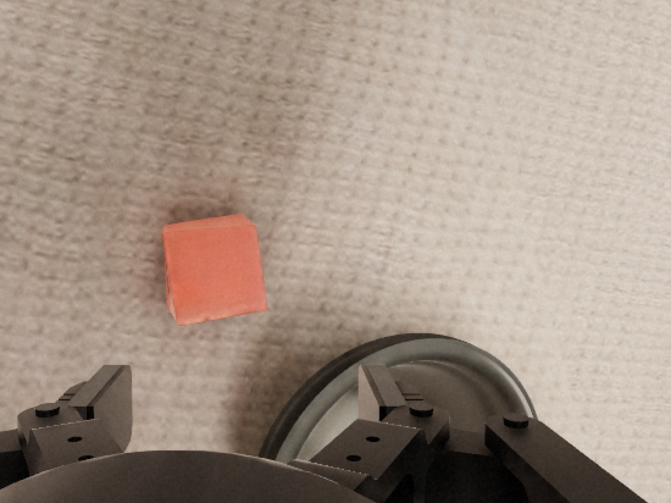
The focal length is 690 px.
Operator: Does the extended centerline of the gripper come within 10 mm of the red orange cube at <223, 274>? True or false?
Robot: False.
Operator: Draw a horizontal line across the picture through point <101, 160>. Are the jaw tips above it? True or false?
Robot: False.
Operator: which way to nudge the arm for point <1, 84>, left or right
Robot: Left.
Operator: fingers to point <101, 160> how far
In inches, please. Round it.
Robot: ~5 in.
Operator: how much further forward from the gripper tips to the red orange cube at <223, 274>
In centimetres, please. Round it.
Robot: ~8 cm.
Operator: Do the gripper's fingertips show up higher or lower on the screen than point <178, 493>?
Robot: Higher.
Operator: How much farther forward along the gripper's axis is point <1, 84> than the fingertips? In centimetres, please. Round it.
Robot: ~9 cm.
